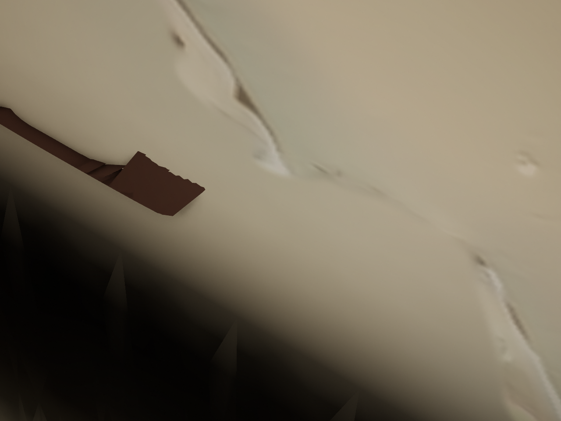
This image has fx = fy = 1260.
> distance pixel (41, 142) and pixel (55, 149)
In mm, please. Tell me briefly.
approx 6 mm
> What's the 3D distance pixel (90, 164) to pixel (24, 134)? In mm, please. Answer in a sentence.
I get 27 mm.
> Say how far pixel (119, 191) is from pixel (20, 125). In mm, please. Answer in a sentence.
My estimate is 43 mm.
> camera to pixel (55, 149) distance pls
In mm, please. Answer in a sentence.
I'd estimate 428 mm.
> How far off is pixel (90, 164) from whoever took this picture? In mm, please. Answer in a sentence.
I'd estimate 424 mm.
